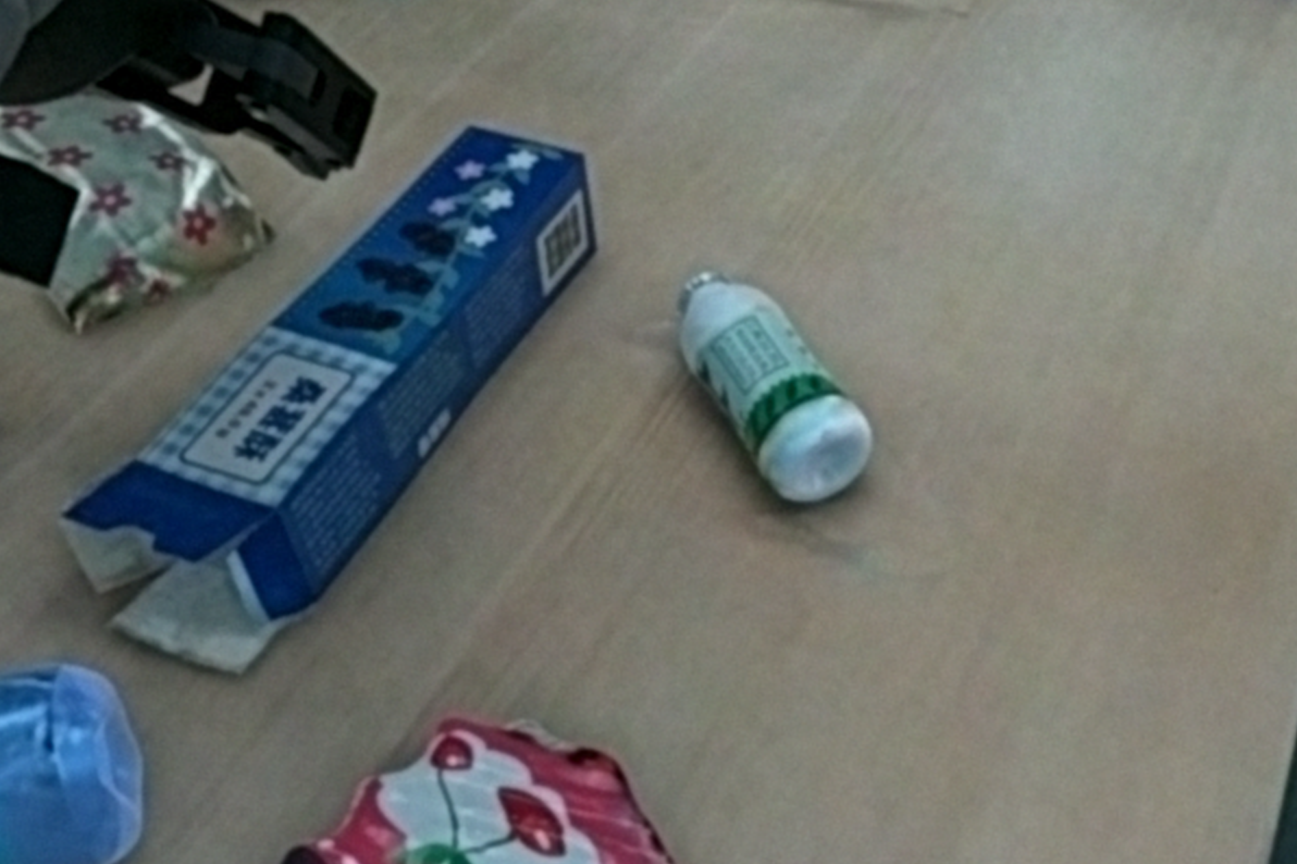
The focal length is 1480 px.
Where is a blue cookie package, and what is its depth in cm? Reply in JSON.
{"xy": [462, 240], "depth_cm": 55.4}
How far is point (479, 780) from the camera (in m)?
0.412
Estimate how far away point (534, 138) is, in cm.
68.6
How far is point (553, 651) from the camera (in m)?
0.490
